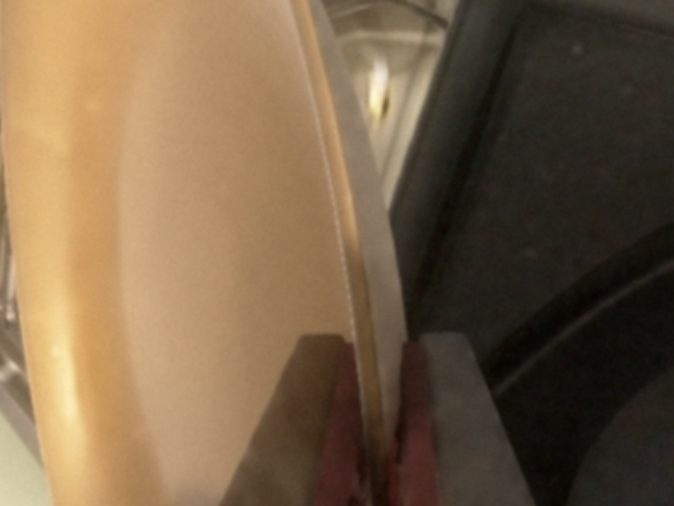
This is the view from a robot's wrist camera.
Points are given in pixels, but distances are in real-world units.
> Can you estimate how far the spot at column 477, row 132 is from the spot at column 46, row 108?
about 163 millimeters
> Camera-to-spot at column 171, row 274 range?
about 179 millimeters
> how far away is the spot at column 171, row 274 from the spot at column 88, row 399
about 90 millimeters
